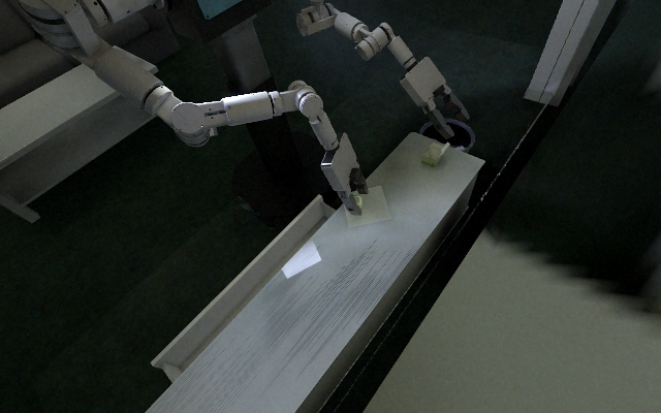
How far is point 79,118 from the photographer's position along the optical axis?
6.446 feet

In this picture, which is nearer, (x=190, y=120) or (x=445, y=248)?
(x=190, y=120)

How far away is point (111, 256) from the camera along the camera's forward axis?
5.958ft

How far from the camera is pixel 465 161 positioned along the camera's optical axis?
49.81 inches

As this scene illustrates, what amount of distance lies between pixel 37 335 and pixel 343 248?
5.472ft

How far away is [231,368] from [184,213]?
1.220 metres

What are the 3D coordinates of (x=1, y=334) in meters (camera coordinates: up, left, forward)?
(-0.656, 1.692, 1.634)

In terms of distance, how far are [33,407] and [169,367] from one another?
0.902 meters

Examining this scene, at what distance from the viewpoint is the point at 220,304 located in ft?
3.741

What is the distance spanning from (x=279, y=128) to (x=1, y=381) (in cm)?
175.9

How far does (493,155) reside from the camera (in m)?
1.815

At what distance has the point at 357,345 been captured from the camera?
3.607ft

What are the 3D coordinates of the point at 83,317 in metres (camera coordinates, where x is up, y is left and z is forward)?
(-0.565, 1.259, 1.617)

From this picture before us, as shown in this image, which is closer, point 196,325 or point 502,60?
point 196,325

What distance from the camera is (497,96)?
2093 mm

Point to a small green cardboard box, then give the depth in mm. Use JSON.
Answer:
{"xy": [434, 150], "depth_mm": 1279}

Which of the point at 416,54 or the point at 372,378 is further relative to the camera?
the point at 416,54

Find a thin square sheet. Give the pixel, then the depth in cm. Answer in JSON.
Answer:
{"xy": [374, 196], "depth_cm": 123.1}

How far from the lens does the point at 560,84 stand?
1858 mm
